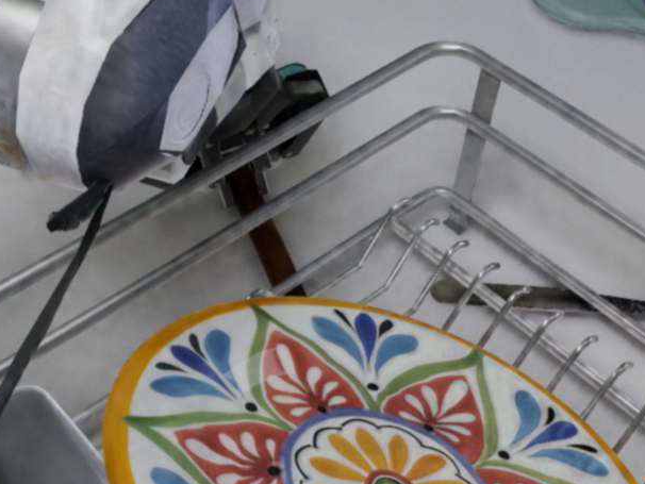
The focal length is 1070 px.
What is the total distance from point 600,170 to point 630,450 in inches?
9.05

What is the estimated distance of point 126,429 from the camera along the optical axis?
44.6cm

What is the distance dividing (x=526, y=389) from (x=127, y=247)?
28.4 centimetres

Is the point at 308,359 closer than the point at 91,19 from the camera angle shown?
No

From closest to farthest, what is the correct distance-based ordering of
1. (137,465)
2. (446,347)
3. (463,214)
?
(137,465)
(446,347)
(463,214)

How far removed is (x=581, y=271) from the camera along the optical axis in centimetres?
68.5

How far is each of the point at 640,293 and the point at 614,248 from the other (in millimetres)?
40

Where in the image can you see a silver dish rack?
(213, 244)

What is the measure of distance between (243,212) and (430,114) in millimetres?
143

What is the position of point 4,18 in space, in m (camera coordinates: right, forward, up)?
(-0.118, 0.399, 0.083)

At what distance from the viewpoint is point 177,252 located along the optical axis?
0.70m

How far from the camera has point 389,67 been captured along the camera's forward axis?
2.052 feet

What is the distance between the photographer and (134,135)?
41.0 centimetres

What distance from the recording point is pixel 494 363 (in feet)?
1.90

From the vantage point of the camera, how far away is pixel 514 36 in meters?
0.86

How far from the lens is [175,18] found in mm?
414

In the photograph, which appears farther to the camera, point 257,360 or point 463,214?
point 463,214

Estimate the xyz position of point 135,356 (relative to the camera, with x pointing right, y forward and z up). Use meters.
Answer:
(-0.086, 0.491, -0.053)
